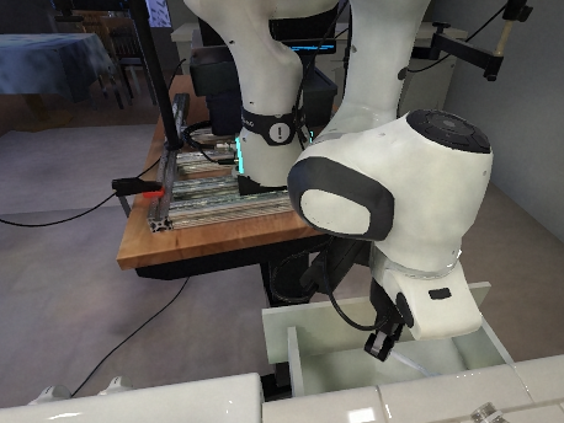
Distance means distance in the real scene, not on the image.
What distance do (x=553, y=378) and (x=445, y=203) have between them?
0.27 metres

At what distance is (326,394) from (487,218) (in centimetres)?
203.5

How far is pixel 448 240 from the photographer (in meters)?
0.26

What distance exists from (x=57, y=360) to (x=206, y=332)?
0.58 metres

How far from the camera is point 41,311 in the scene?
4.961 feet

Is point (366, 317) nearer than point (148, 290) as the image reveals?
Yes

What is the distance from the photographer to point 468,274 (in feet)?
5.07

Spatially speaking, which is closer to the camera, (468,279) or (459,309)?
(459,309)

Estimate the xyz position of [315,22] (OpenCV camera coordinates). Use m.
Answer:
(0.088, -0.479, 0.740)

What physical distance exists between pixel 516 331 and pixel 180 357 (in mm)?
1453

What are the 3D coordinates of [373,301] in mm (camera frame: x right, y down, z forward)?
(112, 109, 364)

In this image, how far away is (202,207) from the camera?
581 millimetres

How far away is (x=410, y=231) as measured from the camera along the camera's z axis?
25.7 centimetres

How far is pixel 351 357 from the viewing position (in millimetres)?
526

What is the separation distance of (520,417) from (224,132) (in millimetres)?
755

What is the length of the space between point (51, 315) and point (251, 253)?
1.38m

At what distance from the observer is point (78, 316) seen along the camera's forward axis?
1.48 metres

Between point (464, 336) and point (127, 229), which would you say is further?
point (127, 229)

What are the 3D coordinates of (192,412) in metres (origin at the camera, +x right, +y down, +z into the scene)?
(-0.087, 0.200, 0.323)

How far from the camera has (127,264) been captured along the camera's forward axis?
55.5 centimetres

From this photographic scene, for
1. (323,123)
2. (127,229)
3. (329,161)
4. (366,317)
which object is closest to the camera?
(329,161)

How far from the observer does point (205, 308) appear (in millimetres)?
1479

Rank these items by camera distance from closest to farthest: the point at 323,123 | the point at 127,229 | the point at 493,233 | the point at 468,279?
the point at 127,229, the point at 323,123, the point at 468,279, the point at 493,233
